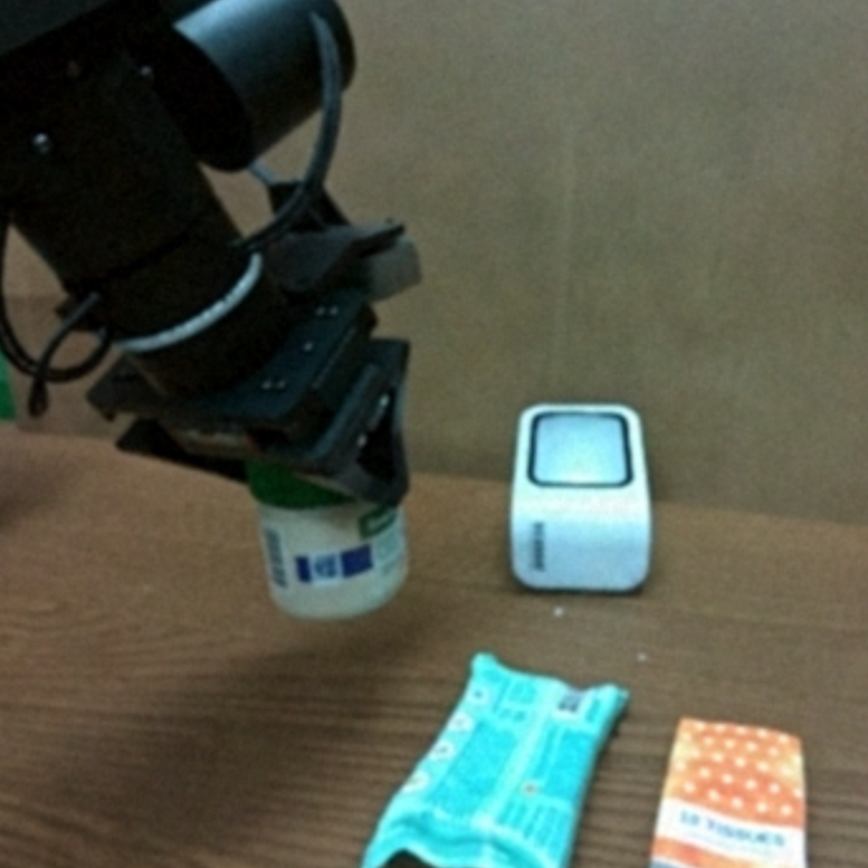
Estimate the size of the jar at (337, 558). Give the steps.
Physical size ≈ 6.3 cm
Edges: (265, 561), (406, 557)
Size in the image = sqrt((406 - 265)^2 + (561 - 557)^2) = 141 px
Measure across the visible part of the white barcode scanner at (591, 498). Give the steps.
Physical size ≈ 8.5 cm
Edges: (513, 498), (647, 498)
Size in the image = 647 - 513 = 134 px
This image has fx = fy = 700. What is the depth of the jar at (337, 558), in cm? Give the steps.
Depth = focal length * physical size / size in the image = 700 * 6.3 / 141 = 31.3 cm
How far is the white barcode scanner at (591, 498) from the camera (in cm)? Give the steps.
Depth = focal length * physical size / size in the image = 700 * 8.5 / 134 = 44.4 cm
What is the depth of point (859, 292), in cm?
49.4
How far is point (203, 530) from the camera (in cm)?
53.6
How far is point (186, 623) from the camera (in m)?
0.421
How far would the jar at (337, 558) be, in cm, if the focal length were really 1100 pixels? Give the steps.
Depth = focal length * physical size / size in the image = 1100 * 6.3 / 141 = 49.1 cm
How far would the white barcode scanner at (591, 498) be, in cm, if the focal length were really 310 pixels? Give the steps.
Depth = focal length * physical size / size in the image = 310 * 8.5 / 134 = 19.7 cm
